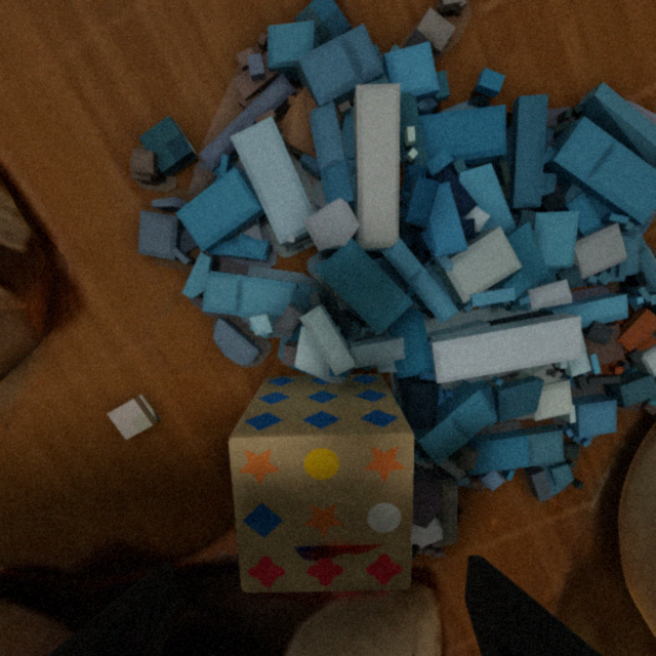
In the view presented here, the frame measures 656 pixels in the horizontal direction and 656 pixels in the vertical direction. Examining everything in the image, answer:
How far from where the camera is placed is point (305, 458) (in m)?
0.088

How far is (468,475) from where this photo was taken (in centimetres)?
14.0

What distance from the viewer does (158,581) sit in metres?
0.069

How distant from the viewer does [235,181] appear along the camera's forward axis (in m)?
0.110

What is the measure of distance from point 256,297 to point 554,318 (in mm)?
122

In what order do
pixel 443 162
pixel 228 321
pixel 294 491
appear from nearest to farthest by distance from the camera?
pixel 294 491, pixel 443 162, pixel 228 321

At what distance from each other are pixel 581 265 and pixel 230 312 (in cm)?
14.6

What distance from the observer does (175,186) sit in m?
0.126

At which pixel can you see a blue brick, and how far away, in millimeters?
(343, 264), 106 millimeters

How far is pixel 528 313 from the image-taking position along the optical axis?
136 mm

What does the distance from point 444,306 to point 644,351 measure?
100mm

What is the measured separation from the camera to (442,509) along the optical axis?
5.39 inches

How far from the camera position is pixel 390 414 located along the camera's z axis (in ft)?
0.322

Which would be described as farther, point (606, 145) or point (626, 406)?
point (626, 406)

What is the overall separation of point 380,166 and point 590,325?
11.2cm

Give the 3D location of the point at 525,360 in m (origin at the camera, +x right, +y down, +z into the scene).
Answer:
(0.079, 0.013, 0.119)

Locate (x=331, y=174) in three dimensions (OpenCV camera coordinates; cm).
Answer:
(0.1, -5.4, 10.5)

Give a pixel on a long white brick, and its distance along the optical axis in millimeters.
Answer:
(524, 339), 117 millimeters

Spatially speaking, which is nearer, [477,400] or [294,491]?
[294,491]

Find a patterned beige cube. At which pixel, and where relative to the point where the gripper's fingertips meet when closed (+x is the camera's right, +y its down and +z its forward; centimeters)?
(352, 479), offset (0.9, -1.9, 1.3)
